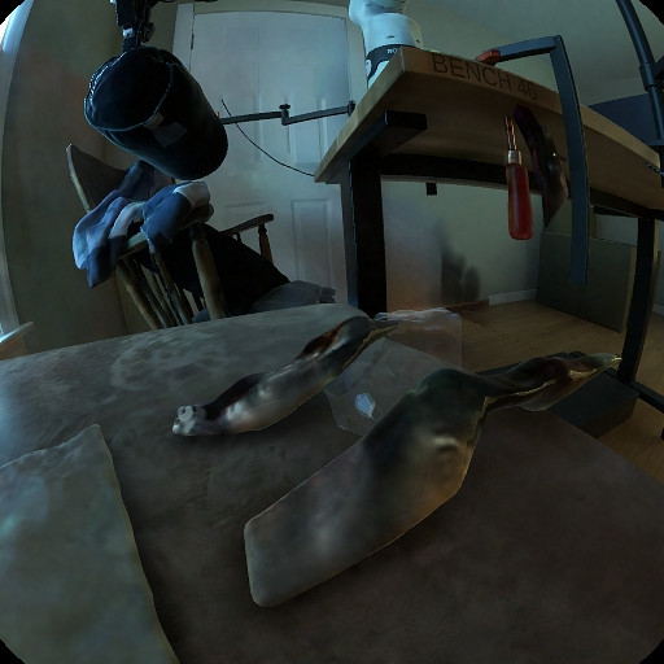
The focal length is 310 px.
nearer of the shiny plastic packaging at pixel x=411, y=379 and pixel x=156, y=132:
The shiny plastic packaging at pixel x=411, y=379
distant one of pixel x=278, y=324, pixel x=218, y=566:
Pixel x=278, y=324
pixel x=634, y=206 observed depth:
580 millimeters
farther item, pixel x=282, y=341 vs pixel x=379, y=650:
Pixel x=282, y=341
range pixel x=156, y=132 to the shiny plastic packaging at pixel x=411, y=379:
473 millimeters
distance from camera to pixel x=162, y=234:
397 millimeters
